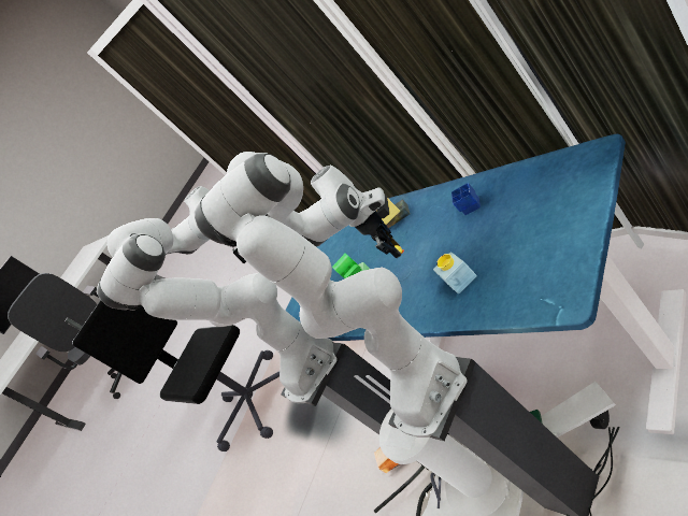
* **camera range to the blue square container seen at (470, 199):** 1.7 metres
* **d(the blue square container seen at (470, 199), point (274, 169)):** 0.8 metres
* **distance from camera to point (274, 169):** 1.1 metres
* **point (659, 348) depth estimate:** 1.7 metres
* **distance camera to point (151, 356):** 3.1 metres
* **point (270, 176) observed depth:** 1.1 metres
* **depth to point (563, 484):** 1.6 metres
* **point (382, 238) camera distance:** 1.6 metres
